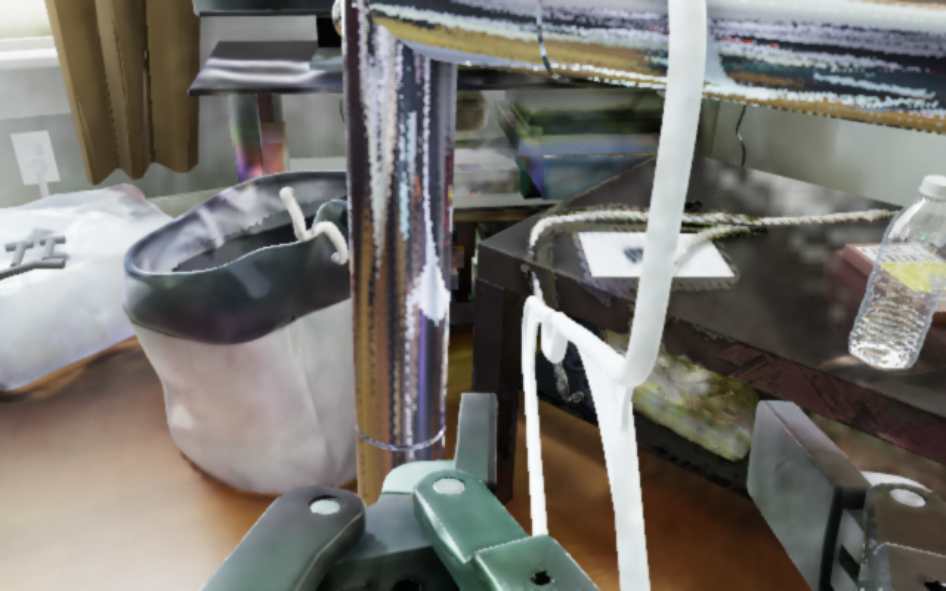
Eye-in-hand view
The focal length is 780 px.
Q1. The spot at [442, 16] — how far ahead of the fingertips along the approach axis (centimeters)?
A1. approx. 1.1cm

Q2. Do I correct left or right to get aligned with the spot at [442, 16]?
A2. left

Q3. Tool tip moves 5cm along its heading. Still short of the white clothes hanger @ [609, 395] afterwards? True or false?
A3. false

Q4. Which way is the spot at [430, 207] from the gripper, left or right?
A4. left

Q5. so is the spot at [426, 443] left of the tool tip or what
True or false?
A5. true

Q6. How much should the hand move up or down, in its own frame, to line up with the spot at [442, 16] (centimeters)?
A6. 8.7cm up

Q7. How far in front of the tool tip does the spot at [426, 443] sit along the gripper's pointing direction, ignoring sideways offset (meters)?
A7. approx. 0.047m

